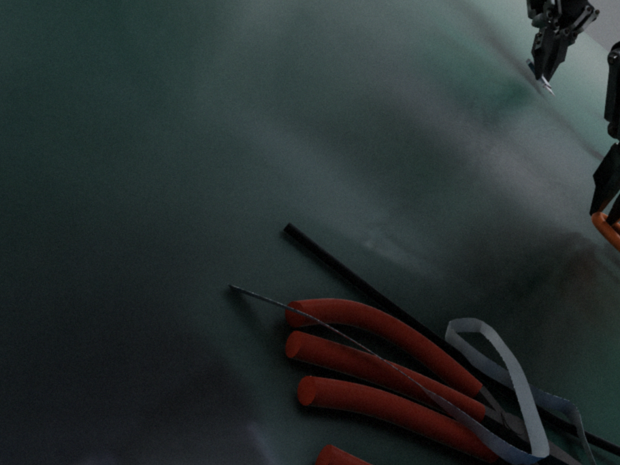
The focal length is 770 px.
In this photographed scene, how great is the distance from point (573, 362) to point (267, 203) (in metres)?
0.15

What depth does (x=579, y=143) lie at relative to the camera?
74.2cm

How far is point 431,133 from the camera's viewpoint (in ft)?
1.48

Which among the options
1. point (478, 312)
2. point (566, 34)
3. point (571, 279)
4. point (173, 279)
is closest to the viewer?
point (173, 279)

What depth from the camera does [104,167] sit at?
0.22 m

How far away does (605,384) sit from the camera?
320 mm

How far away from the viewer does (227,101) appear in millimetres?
309

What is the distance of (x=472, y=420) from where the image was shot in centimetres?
21.1

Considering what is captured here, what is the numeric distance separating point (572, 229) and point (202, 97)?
281 millimetres

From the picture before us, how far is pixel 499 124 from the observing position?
582 mm

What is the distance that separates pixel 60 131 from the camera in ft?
0.73

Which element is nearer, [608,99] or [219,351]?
[219,351]

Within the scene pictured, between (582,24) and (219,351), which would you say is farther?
(582,24)

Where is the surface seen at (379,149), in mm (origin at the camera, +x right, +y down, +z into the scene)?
(34, -41, 374)

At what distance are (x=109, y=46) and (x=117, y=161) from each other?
7.3cm

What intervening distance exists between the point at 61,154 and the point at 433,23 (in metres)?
0.60

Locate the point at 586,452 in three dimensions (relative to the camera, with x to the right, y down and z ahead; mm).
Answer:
(94, 75, 256)
